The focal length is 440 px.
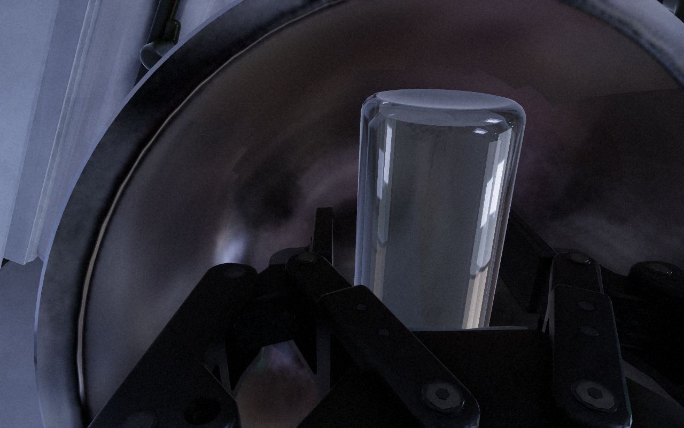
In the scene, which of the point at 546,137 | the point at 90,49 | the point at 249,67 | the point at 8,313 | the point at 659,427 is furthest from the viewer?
the point at 8,313

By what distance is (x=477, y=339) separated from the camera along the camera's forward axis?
0.095 metres

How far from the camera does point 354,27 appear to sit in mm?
109

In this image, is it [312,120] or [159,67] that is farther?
[312,120]

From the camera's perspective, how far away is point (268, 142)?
156mm

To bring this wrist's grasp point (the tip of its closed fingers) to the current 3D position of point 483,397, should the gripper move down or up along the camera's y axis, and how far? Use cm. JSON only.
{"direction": "down", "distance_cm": 2.9}

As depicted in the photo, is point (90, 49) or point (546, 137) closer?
point (546, 137)

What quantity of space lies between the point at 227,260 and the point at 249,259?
0.033 ft

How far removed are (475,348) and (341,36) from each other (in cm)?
8.2

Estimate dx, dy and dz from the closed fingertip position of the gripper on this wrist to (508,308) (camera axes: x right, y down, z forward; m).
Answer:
(0.044, 0.036, 0.015)

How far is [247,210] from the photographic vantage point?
167 millimetres

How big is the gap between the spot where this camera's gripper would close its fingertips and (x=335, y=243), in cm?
3.6

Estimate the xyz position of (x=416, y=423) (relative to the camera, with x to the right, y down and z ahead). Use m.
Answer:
(0.012, 0.033, 0.070)

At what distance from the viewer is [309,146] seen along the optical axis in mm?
169

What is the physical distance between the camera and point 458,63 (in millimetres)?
139

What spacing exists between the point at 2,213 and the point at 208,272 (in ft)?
0.431

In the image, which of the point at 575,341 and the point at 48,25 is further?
the point at 48,25

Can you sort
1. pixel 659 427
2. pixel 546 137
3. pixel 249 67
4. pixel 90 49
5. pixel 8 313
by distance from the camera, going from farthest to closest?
pixel 8 313 > pixel 90 49 > pixel 546 137 > pixel 249 67 > pixel 659 427

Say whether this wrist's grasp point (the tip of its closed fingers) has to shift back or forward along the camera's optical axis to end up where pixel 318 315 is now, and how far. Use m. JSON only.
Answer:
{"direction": "back", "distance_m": 0.070}

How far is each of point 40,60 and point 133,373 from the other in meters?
0.135

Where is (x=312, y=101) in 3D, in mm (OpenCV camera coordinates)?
(-10, -38, 151)

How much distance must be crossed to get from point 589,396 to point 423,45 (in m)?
0.100

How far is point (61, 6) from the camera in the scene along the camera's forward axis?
16.3cm

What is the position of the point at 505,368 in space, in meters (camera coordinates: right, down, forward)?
(0.032, 0.031, 0.087)

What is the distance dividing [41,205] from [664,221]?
0.247 m

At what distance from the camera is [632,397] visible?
82 millimetres

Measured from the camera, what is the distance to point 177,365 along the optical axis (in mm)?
84
